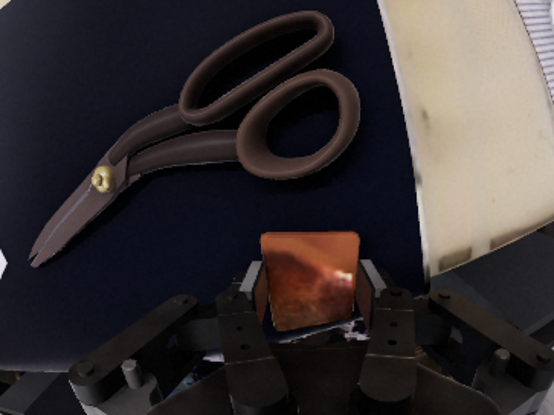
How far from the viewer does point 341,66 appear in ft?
0.49

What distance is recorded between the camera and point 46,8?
15.3cm

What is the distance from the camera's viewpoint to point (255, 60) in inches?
6.02

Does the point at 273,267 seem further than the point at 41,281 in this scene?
No

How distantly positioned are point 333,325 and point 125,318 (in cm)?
14.7

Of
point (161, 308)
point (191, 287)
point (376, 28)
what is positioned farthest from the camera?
point (191, 287)

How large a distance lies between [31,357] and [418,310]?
0.36 m

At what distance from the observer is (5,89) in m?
0.17

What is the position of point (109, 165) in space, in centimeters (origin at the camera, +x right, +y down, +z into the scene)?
(-9.9, -2.3, 15.8)

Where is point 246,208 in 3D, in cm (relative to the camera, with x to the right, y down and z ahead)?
(-1.7, 0.0, 16.9)

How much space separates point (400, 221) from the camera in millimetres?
163

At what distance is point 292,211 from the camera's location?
0.17 meters

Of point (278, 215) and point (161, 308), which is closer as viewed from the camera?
point (161, 308)

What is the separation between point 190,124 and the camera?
149 millimetres

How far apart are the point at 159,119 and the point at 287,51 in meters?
0.08

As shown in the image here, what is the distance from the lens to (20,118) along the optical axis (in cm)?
17.1

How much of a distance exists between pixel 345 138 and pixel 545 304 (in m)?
0.24
